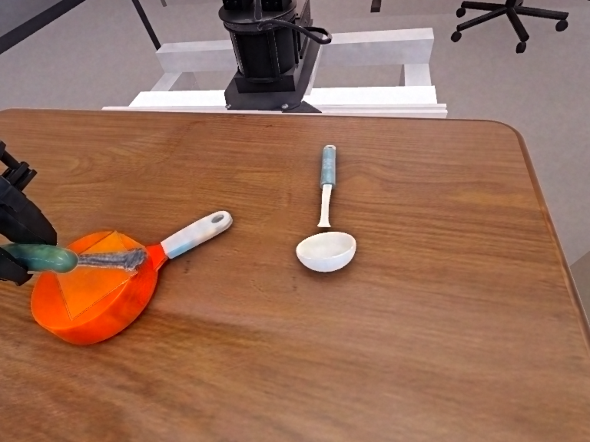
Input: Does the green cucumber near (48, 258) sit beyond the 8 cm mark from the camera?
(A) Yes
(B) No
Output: A
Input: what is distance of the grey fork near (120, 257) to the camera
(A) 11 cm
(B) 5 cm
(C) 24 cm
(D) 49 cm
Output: C
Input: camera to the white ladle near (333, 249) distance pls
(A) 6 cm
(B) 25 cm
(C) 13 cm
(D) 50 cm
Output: B
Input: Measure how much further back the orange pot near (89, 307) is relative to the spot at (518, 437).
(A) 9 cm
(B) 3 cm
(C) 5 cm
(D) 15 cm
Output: C
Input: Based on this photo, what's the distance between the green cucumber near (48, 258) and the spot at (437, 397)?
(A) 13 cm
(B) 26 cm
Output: B
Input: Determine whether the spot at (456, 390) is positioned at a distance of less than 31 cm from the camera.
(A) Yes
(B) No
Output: A
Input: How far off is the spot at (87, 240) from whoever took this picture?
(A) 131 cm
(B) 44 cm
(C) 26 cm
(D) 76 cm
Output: C
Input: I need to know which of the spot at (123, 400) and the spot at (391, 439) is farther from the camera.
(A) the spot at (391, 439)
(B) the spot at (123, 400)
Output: B
